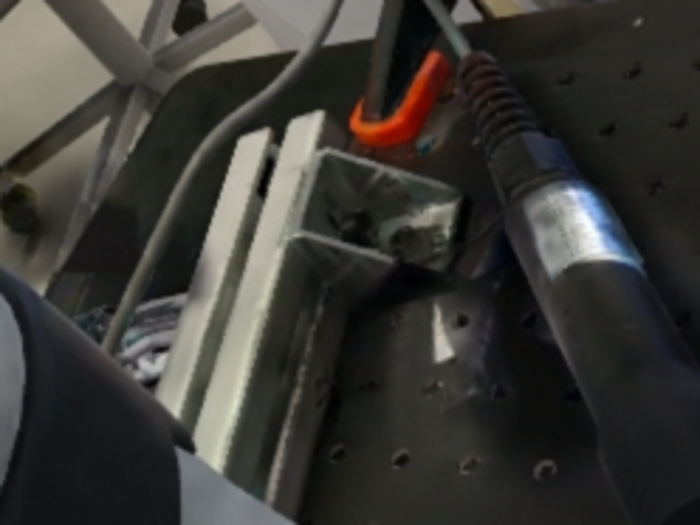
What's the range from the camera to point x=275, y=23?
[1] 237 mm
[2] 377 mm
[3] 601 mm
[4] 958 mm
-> 4
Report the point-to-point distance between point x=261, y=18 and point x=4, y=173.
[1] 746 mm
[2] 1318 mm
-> 2
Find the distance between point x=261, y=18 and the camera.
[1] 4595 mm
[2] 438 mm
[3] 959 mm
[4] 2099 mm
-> 3
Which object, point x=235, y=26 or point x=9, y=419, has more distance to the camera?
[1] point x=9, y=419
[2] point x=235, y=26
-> 2
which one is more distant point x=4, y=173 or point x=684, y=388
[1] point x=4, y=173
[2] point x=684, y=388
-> 1
